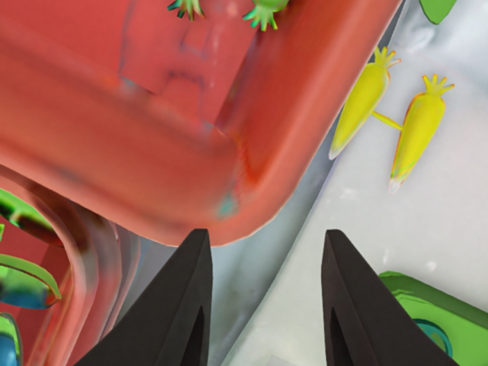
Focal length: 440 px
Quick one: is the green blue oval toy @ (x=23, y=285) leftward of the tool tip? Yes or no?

Yes.

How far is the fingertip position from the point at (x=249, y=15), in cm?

7.9 cm.

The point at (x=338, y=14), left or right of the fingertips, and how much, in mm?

Right 18 mm.

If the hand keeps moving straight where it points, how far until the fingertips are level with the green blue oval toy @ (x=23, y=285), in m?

0.034 m.

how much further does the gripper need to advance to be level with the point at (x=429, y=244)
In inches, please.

2.5 in.

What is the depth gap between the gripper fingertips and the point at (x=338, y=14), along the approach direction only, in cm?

5.1 cm.

